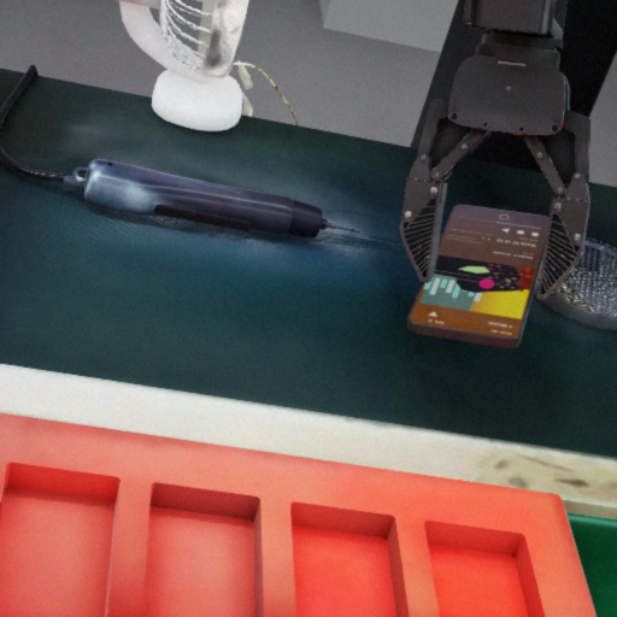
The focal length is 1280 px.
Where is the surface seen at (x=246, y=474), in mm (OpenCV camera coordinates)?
(-37, 100, 773)

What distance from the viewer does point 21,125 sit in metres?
1.060

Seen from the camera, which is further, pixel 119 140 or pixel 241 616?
pixel 119 140

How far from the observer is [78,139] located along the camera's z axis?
1065 millimetres

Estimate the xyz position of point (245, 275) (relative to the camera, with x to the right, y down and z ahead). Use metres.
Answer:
(-0.048, -0.025, 0.965)

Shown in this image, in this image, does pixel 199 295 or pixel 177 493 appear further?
pixel 199 295

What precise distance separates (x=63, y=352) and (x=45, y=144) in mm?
265

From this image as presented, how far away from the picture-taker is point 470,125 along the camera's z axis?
33.79 inches

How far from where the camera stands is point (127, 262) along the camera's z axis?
0.943 m

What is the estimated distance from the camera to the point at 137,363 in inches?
33.61

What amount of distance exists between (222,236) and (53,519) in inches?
12.95

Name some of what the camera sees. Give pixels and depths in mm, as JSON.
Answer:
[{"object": "black cord", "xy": [29, 171], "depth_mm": 988}, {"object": "white electric fan", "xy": [191, 92], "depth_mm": 1138}, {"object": "smartphone", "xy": [479, 244], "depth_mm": 943}, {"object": "dark electric screwdriver", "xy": [195, 197], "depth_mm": 983}]

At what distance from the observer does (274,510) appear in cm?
75.4

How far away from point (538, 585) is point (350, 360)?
8.89 inches

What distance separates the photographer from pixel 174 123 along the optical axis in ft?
3.690

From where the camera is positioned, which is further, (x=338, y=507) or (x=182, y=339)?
(x=182, y=339)

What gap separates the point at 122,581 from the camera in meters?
0.684

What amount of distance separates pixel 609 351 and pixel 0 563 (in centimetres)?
51.5
